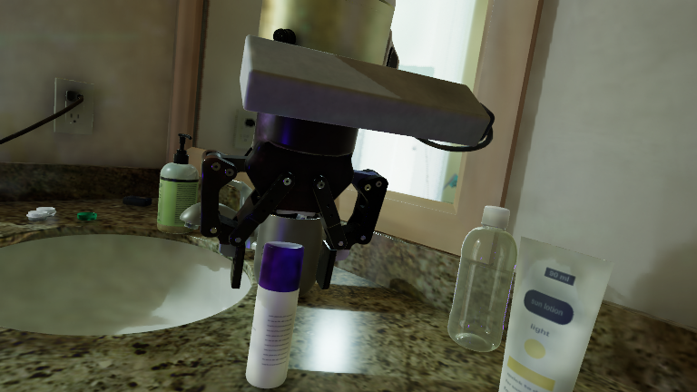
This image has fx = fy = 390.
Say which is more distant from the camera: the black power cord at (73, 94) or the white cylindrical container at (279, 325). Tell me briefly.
That would be the black power cord.
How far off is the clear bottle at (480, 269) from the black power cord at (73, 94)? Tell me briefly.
My estimate is 87.9 cm.
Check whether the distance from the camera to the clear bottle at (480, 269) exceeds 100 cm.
nope
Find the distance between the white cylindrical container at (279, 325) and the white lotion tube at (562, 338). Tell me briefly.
Looks like 20.5 cm.
